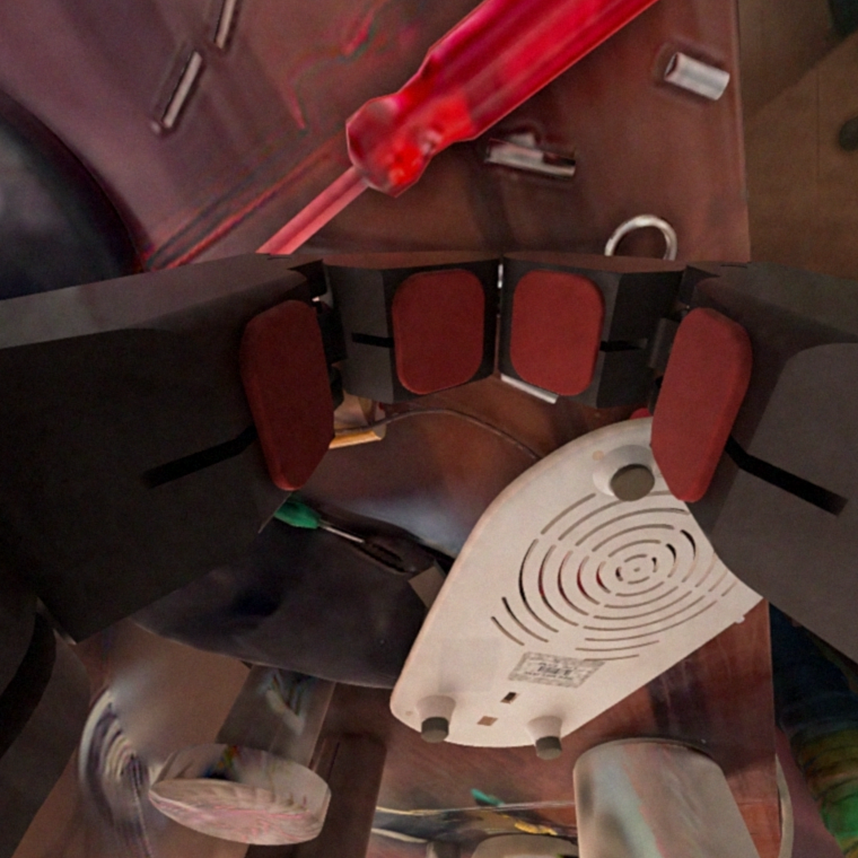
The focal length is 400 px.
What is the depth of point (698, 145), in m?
0.131
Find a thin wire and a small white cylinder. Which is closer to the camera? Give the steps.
Thin wire: pixel (469, 417), depth ≈ 18.1 cm
Small white cylinder: pixel (714, 79), depth ≈ 11.9 cm
Compare the depths: 11.9 < 18.1
Answer: small white cylinder
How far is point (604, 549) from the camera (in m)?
0.191
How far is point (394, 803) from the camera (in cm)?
44.2
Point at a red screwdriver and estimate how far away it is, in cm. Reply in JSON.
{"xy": [426, 116], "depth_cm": 11.3}
